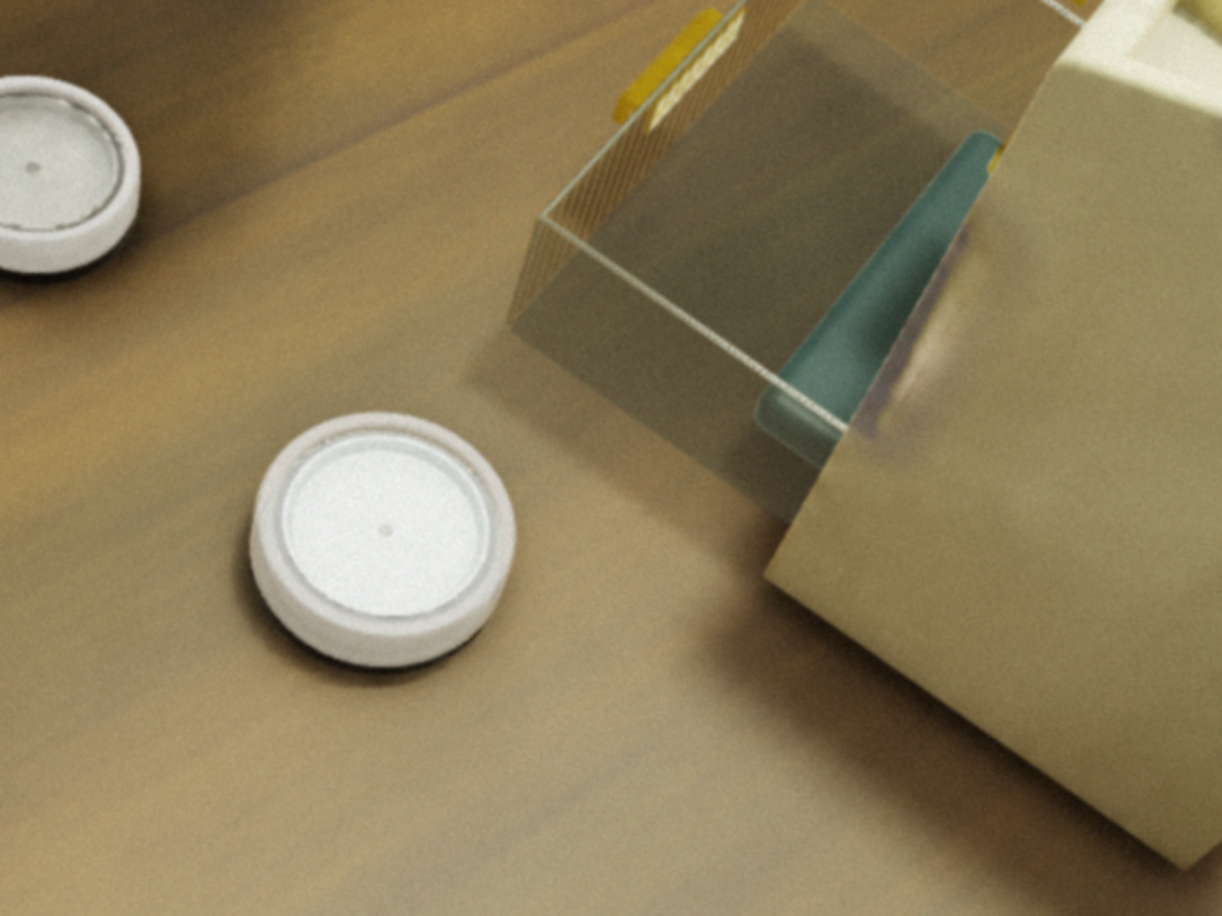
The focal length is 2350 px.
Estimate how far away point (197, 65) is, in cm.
72.9
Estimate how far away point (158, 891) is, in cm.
61.1
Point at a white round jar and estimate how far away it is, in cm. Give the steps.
Location: (421, 554)
Edge pixels: (360, 673), (403, 415)
Apparent span = sqrt((403 - 360)**2 + (673 - 415)**2) = 262 px
Physical span ~ 7.5 cm
Depth = focal length * physical span / apparent span = 2350 * 7.5 / 262 = 67.3 cm
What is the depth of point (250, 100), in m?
0.73
